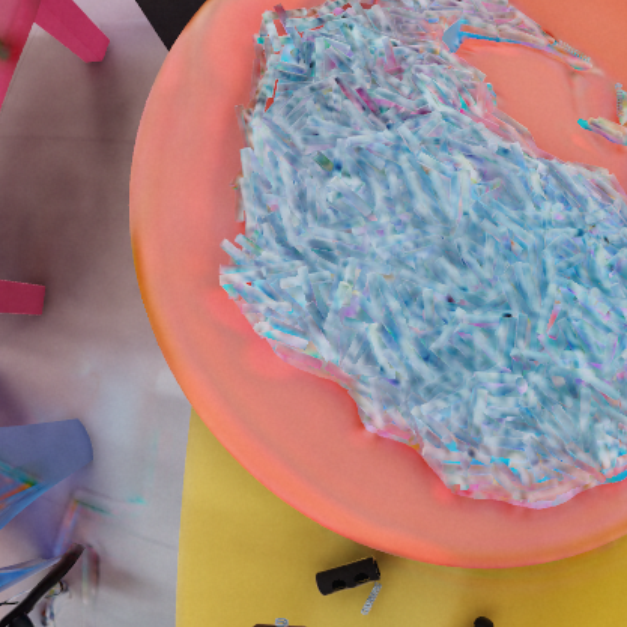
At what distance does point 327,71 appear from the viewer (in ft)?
0.381

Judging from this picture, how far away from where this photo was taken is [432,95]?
0.373ft

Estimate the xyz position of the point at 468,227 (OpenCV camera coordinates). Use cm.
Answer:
(4.0, -2.3, 11.3)

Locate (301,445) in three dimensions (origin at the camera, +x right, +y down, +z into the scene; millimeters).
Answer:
(-3, 32, 108)

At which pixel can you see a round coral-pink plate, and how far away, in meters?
[366,499], 0.104 meters

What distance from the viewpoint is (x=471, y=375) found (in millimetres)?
106

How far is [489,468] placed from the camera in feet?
0.340

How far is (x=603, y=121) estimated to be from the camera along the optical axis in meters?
0.114

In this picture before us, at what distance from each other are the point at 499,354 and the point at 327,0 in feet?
0.366

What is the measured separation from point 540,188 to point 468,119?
0.028 m

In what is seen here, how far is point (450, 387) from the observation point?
10.9 cm

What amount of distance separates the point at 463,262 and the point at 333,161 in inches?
1.68

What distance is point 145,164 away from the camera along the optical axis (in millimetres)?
106

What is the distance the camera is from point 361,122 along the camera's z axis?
11.5 cm

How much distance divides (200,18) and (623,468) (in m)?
0.168
